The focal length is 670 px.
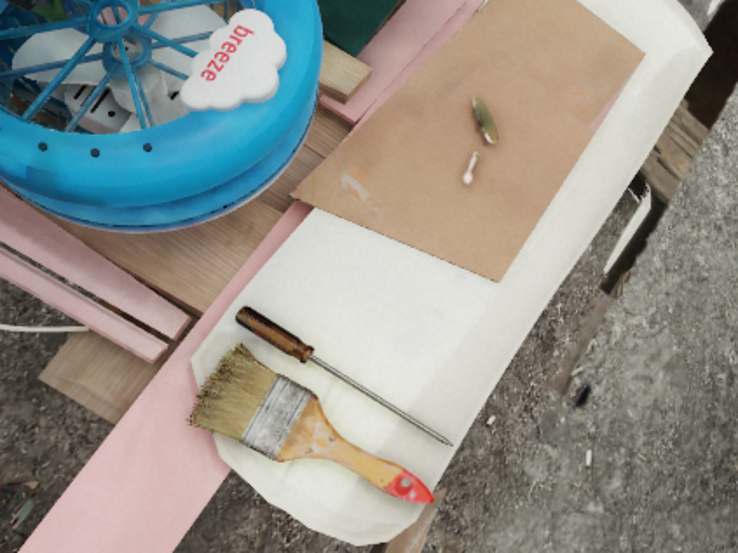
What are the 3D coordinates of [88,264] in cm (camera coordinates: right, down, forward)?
(-24.7, -1.0, 62.1)

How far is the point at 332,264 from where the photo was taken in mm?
637

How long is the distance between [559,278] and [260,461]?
0.34 meters

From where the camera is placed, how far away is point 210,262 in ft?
2.13

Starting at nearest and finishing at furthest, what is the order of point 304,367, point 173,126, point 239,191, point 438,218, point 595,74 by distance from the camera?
point 173,126
point 239,191
point 304,367
point 438,218
point 595,74

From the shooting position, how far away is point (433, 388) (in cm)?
61.4

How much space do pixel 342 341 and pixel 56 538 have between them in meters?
0.29

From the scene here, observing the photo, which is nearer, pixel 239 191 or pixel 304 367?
pixel 239 191

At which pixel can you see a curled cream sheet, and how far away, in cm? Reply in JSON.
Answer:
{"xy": [435, 328], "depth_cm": 62.9}

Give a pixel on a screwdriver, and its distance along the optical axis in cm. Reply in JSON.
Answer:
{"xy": [274, 330], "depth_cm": 59.9}

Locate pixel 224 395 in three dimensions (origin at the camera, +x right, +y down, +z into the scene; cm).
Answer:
(-12.5, 10.3, 59.4)

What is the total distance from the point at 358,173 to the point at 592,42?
1.109 feet

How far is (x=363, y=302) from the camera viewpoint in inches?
24.72

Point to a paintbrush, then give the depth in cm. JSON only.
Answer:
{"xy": [262, 419], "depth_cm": 59.0}

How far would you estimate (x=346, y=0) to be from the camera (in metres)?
0.74

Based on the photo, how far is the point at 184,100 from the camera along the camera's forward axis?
1.553 ft

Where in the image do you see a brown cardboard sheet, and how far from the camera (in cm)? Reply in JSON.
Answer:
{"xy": [393, 175], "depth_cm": 67.4}

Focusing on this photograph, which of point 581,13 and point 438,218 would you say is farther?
point 581,13

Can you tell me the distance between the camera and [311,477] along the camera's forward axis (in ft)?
1.96

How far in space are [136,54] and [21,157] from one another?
151 mm

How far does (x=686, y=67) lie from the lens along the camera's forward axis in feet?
2.67
